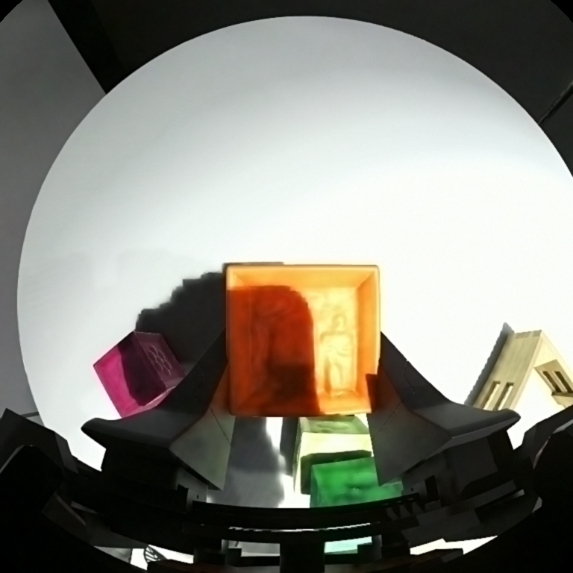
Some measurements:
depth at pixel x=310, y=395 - 90 mm
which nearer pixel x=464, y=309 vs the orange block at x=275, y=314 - The orange block at x=275, y=314
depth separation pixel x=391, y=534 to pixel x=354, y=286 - 48 mm
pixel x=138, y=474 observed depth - 51 mm
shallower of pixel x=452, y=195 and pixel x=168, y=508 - Pixel x=168, y=508
